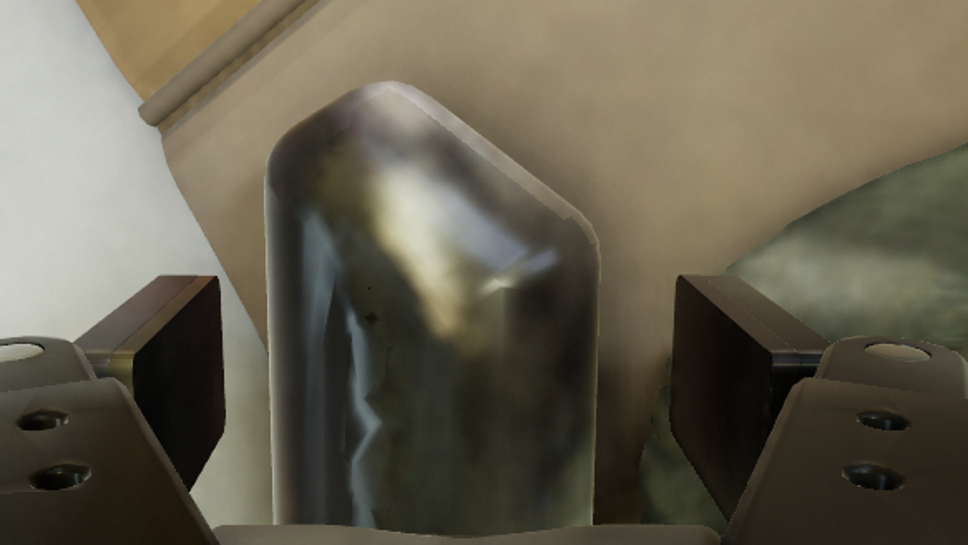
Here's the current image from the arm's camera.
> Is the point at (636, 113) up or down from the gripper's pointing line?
Up
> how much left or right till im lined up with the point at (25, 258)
Left: 7.9 cm
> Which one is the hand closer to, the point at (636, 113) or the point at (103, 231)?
The point at (636, 113)
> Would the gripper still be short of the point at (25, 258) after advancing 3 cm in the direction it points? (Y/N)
Y
